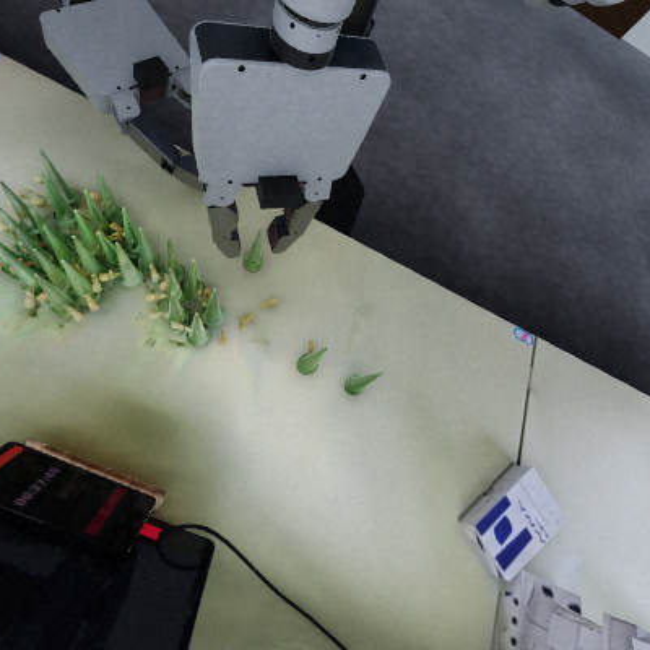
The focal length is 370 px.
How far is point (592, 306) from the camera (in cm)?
181.7
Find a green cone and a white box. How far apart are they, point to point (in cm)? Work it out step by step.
Green cone: at (147, 254), depth ≈ 48.4 cm
White box: at (520, 528), depth ≈ 52.1 cm
Difference in the image plane ≈ 63.5 cm
Depth difference = 52.1 − 48.4 = 3.7 cm
Straight-line distance = √(difference in the image plane² + depth difference²) = √(63.5² + 3.7²) = 63.6 cm
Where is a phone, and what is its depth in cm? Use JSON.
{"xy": [62, 485], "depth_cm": 35.8}
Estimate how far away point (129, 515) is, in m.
0.36
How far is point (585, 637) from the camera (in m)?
0.41
